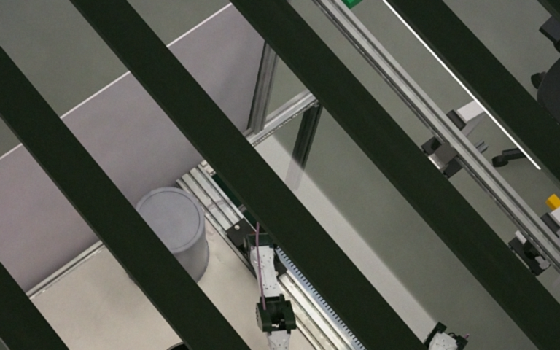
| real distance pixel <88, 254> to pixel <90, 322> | 22cm |
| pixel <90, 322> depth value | 412cm |
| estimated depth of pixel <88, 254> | 425cm |
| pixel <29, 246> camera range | 389cm |
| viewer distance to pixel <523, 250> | 433cm |
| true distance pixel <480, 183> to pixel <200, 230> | 92cm |
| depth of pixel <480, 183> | 334cm |
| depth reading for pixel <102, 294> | 416cm |
